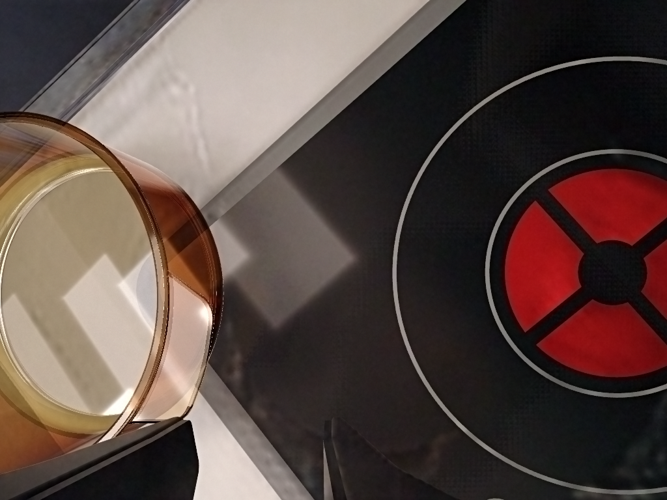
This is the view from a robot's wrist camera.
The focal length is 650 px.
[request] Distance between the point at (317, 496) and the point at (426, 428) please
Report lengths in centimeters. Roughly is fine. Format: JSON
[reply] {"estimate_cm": 3}
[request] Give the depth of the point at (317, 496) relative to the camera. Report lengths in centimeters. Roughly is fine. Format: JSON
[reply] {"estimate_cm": 17}
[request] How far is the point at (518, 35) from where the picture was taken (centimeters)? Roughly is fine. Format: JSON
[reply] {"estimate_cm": 16}
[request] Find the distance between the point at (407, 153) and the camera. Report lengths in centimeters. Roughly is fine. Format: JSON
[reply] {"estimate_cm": 17}
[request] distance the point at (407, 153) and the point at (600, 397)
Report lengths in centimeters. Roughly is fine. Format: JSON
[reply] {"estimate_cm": 8}
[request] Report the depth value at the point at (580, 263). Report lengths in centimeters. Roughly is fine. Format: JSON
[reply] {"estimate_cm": 16}
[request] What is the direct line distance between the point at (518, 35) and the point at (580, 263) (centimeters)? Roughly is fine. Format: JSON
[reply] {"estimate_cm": 6}
